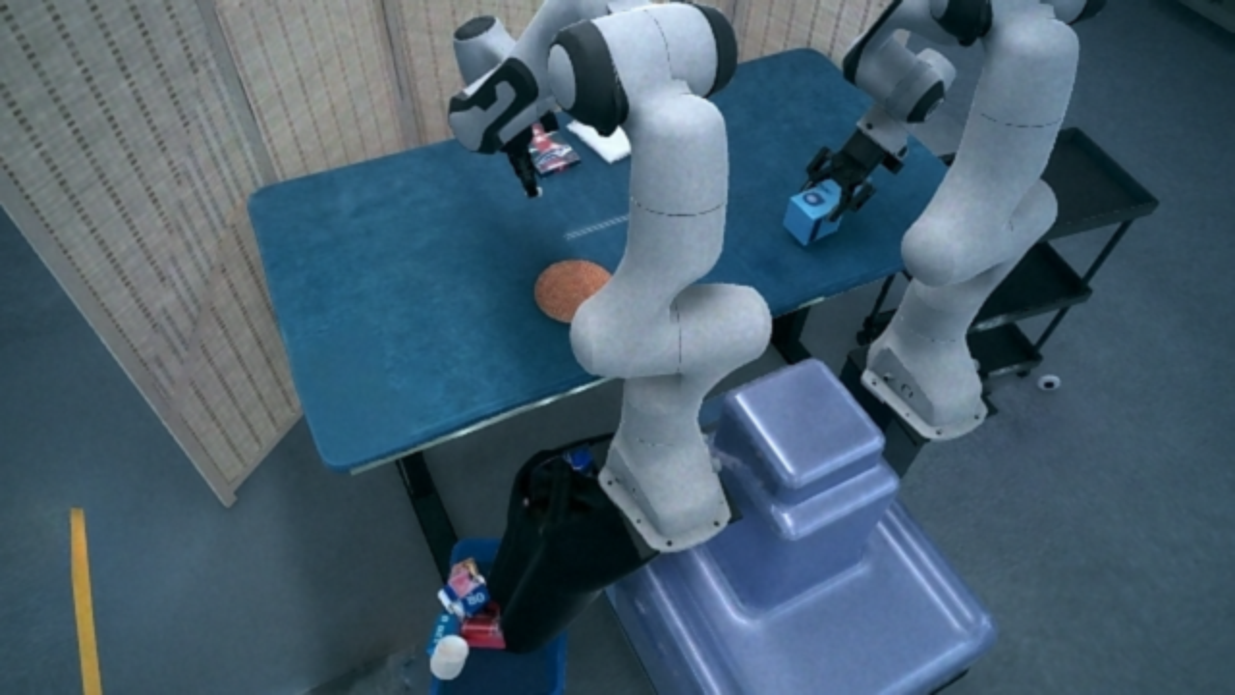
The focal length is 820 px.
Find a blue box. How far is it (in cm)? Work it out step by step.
Position in the image: (826, 195)
Endpoints: (804, 192), (827, 235)
Span in pixels = sqrt((827 - 804)^2 + (235 - 192)^2) = 49 px
True span: about 9.8 cm
Distance from the camera = focal length * true span / span in pixels = 820 * 9.8 / 49 = 164.0 cm
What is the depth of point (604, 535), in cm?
144.9
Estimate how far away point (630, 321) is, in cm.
96.6
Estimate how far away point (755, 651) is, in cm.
147.9
